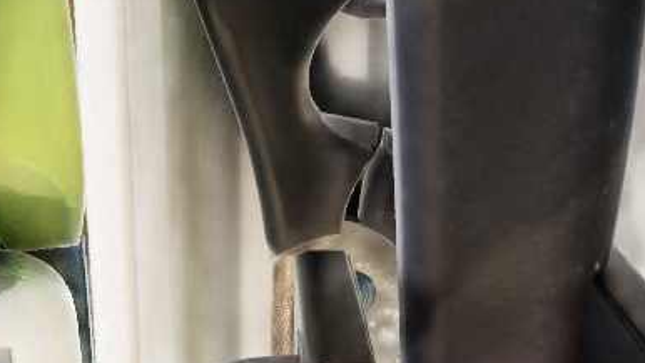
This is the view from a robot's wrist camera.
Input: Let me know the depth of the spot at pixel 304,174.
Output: 7.4 inches
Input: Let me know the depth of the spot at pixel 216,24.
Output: 6.9 inches
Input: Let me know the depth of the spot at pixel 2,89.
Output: 7.2 inches
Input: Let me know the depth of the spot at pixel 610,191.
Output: 6.0 inches
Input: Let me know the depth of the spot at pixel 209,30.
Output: 7.0 inches
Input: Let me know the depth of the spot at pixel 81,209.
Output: 7.6 inches
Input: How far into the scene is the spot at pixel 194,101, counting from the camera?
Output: 7.6 inches
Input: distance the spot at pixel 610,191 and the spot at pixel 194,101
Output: 2.7 inches
